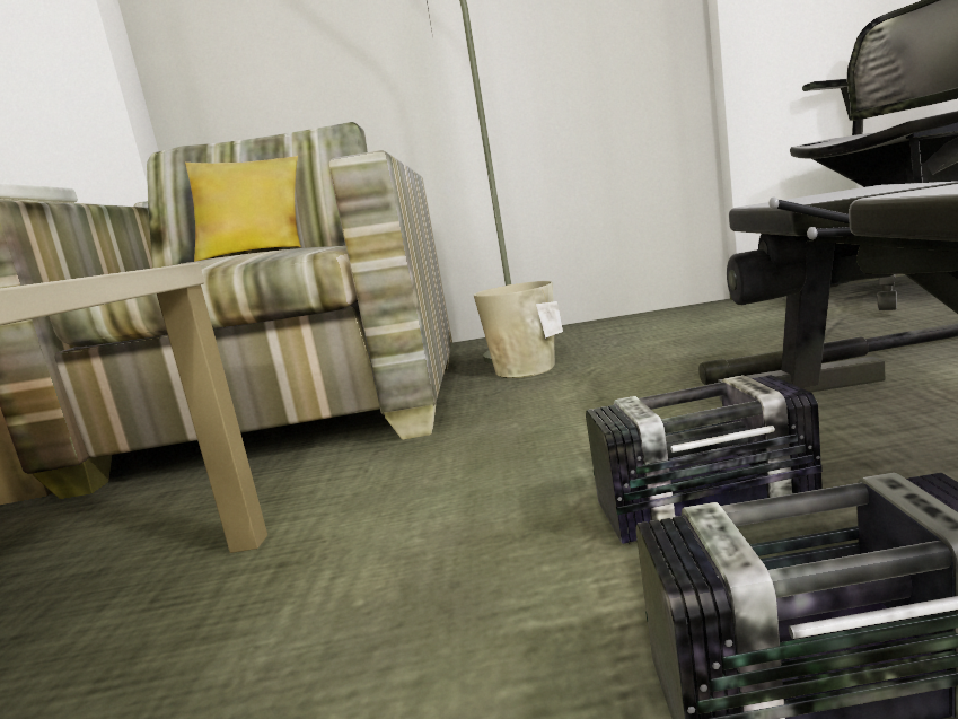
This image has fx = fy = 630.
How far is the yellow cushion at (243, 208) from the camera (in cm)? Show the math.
Real size ≈ 24.3 cm
Edges: (194, 211), (294, 205)
Size in pixels = √((294 − 194)² + (211 − 205)²) = 100 px
Distance from the camera = focal length × real size ÷ size in pixels = 630 × 24.3 ÷ 100 = 153.1 cm
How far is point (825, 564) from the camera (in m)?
0.469
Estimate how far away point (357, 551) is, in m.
0.931
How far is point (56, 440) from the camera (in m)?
1.284
